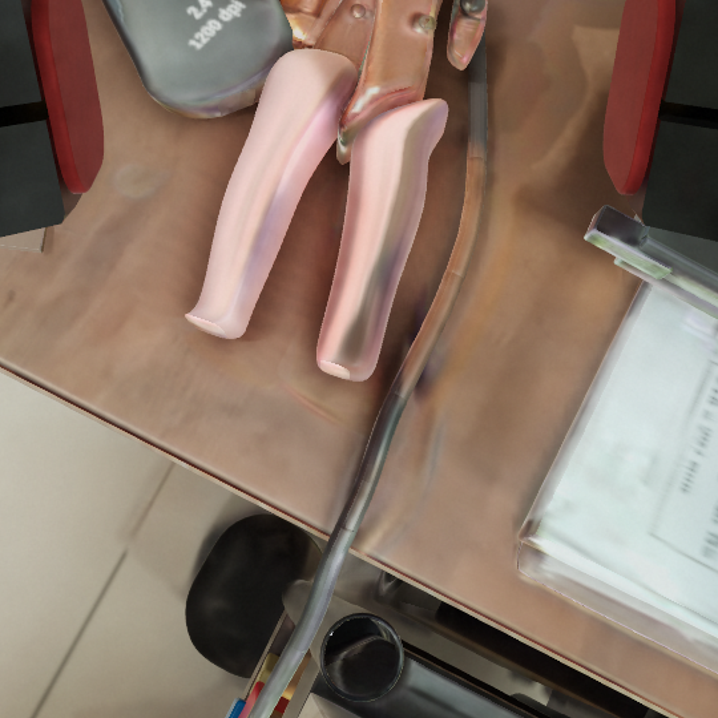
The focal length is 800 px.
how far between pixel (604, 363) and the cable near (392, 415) 3.0 in
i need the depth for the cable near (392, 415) 10.1 in
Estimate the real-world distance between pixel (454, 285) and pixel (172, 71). 4.7 in
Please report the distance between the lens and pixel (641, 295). 11.0 in
